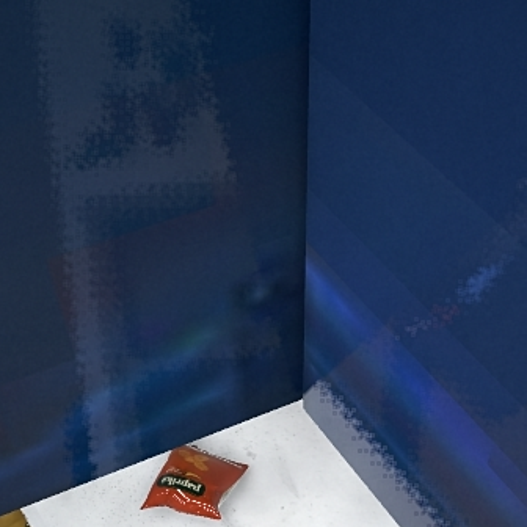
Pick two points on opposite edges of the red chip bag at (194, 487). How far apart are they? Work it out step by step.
Actual size ≈ 10.7 cm
Edge pixels: (161, 470), (222, 502)
Size in the image = √((222 - 161)² + (502 - 470)²) = 69 px
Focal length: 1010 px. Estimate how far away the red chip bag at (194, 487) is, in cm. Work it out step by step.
Depth = focal length × actual size / size in the image = 1010 × 10.7 / 69 = 156.6 cm
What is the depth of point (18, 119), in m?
0.633
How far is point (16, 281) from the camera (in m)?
0.738
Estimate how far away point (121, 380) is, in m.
0.881
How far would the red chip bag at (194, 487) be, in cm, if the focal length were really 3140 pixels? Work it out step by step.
Depth = focal length × actual size / size in the image = 3140 × 10.7 / 69 = 486.9 cm
